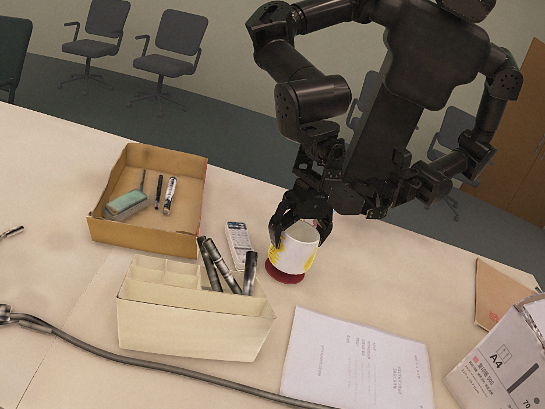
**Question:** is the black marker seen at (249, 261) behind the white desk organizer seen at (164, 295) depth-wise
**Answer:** Yes

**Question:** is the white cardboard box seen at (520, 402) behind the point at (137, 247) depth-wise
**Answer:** No

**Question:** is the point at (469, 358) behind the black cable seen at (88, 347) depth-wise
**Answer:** Yes

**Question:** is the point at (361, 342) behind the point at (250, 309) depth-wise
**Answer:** Yes

